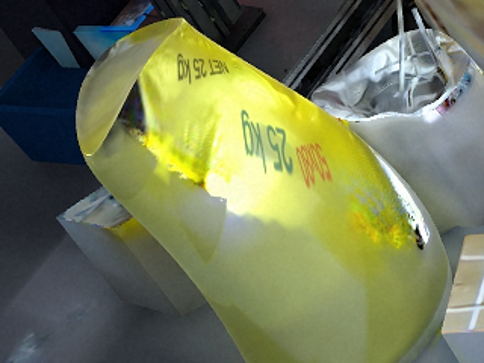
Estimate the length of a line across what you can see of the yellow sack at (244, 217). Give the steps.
True span ≈ 43.7 cm
Edges: (182, 267), (353, 132)
Span in the image = √((353 - 182)² + (267 - 132)²) = 218 px
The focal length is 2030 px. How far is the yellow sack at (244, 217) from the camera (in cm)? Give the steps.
Depth = focal length · true span / span in the image = 2030 · 43.7 / 218 = 406.9 cm
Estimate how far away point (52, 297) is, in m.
4.800
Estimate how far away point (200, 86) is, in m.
3.965
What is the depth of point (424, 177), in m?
4.201
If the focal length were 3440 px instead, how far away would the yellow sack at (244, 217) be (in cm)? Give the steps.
Depth = focal length · true span / span in the image = 3440 · 43.7 / 218 = 689.6 cm
